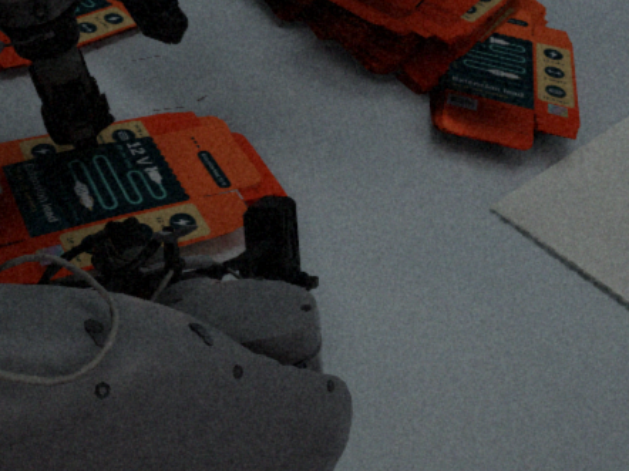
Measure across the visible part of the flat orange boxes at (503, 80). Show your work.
True size ≈ 17.8 cm
Endpoints: (432, 88), (574, 74)
Size in pixels = √((574 − 432)² + (88 − 74)²) = 143 px
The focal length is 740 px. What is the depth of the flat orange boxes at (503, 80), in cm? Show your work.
Distance = focal length × true size / size in pixels = 740 × 17.8 / 143 = 92.1 cm
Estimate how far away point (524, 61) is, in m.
0.903
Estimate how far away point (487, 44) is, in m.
0.921
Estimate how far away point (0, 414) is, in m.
0.217
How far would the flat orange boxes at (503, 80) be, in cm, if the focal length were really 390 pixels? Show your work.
Distance = focal length × true size / size in pixels = 390 × 17.8 / 143 = 48.5 cm
